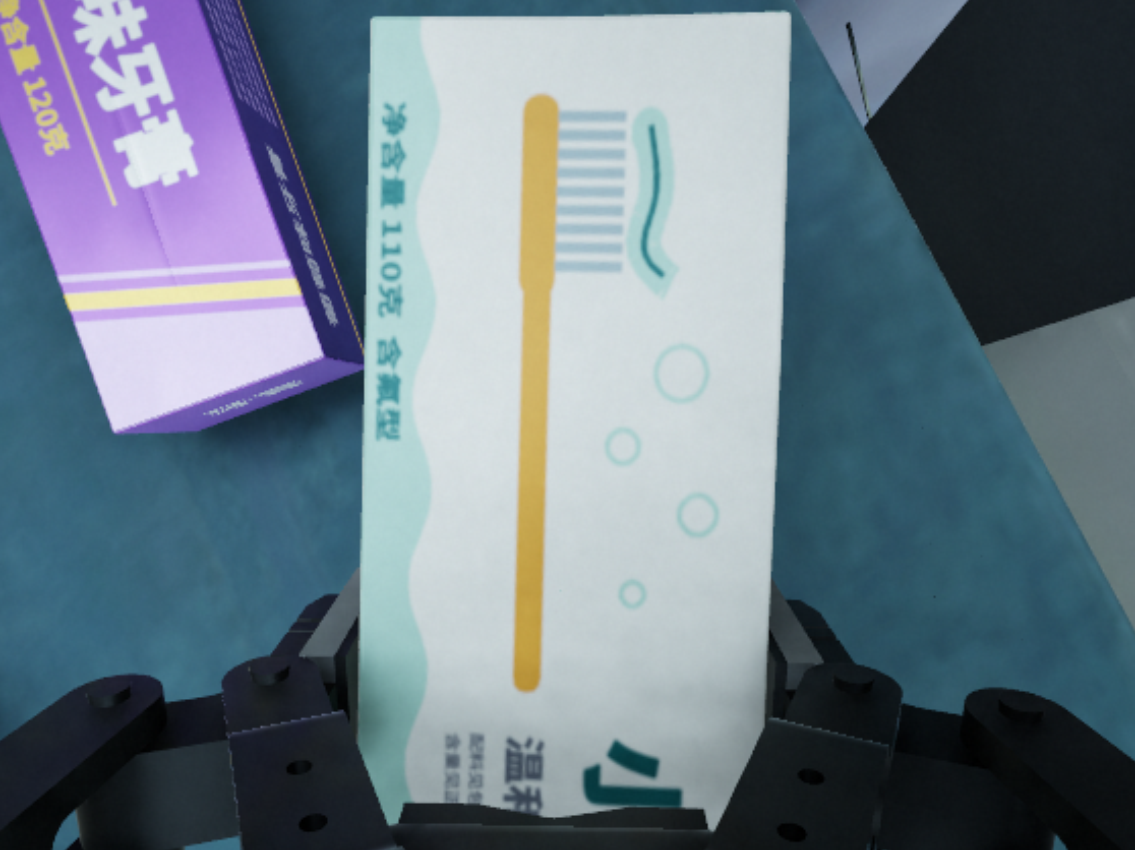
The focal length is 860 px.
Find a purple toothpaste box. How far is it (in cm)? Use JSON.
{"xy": [171, 283], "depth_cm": 20.0}
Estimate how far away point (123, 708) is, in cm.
10.4
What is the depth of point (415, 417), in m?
0.121
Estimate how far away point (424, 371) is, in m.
0.121
